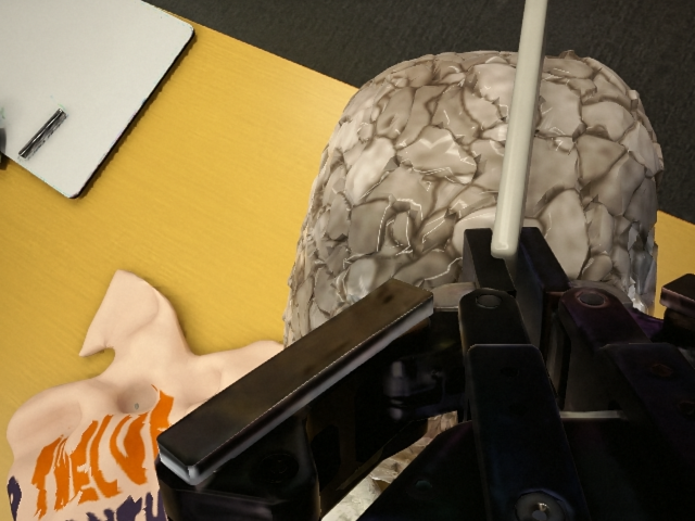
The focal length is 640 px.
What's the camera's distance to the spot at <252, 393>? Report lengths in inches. Approximately 3.8 in
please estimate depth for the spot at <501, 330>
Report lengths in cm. Approximately 11.6 cm
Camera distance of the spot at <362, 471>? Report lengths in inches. Approximately 4.7 in
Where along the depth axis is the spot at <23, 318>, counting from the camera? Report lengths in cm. Approximately 56.8 cm
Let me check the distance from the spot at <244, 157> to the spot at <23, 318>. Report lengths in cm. Approximately 24.5 cm
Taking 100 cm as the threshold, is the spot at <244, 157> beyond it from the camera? No
